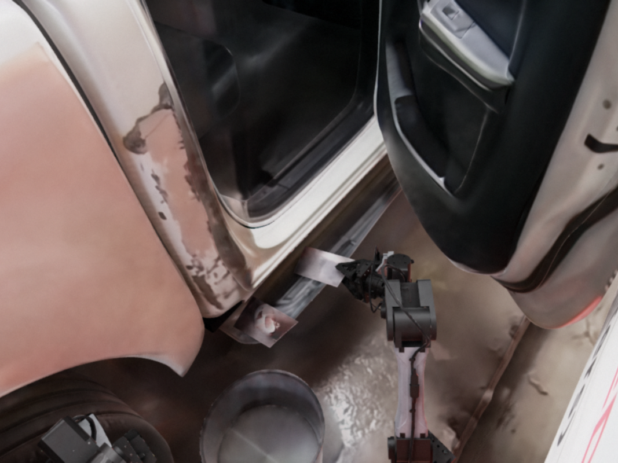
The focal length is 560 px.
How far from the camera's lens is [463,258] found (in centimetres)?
115.7

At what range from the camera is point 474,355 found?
5.717 feet

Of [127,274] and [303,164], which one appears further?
[303,164]

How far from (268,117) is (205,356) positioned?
0.782 metres

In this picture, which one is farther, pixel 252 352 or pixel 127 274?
pixel 252 352

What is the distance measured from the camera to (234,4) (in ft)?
7.259

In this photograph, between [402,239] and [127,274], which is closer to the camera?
[127,274]

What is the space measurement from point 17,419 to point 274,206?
2.394 ft

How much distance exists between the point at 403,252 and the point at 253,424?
85.9 cm

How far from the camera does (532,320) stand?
120.8 cm

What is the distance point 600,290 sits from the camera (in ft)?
3.311

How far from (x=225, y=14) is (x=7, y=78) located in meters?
1.658

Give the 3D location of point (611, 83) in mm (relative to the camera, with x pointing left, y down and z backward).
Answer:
(-380, -186, -714)

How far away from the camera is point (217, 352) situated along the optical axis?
5.962 feet

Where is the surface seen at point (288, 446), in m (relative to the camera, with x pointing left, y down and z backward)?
(0.053, 0.545, -1.429)

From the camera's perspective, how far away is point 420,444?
3.648 feet

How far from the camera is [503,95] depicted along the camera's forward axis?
86.1cm
